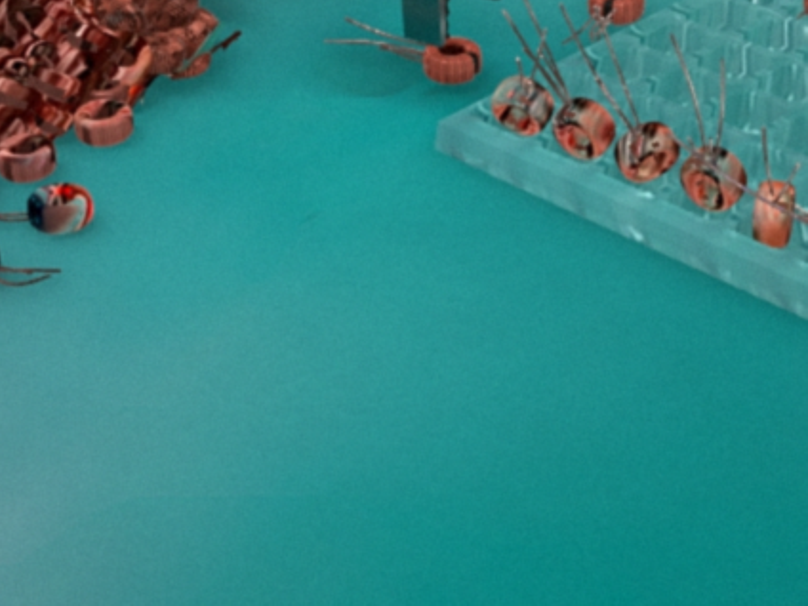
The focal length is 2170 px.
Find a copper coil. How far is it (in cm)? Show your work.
Position in the image: (446, 65)
Endpoints: (333, 40), (482, 66)
Size in pixels = √((482 − 333)² + (66 − 40)²) = 151 px
Real size ≈ 7.3 cm
Distance = focal length × real size ÷ size in pixels = 2170 × 7.3 ÷ 151 = 104.9 cm
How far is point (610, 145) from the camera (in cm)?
93.7
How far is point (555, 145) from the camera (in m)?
0.937
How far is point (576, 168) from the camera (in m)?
0.913
